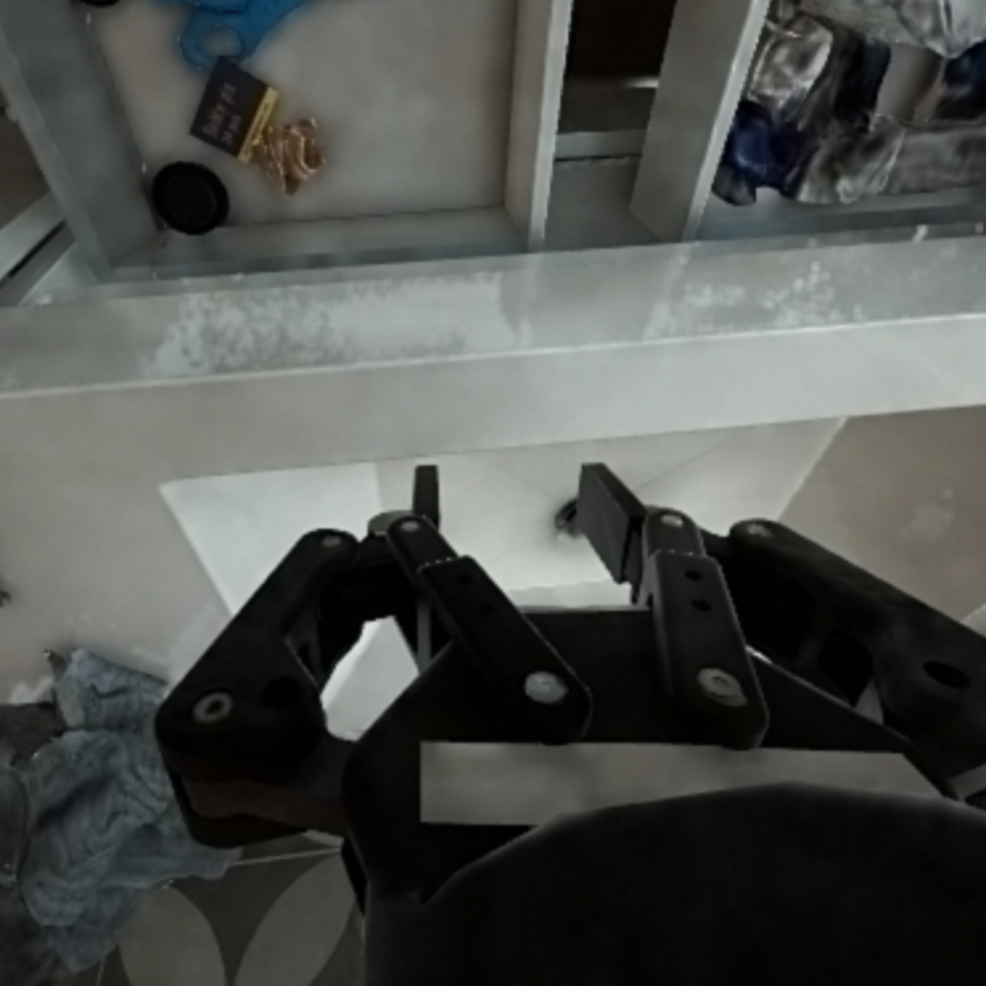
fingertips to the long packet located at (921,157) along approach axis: 267 mm.
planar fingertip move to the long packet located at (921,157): Right: 337 mm, up: 129 mm.
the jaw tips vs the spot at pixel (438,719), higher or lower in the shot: Higher.
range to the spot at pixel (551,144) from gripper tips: 254 mm.
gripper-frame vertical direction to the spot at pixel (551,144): Up.
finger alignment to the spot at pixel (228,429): Left: 104 mm, up: 6 mm.
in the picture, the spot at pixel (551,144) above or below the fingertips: Above.
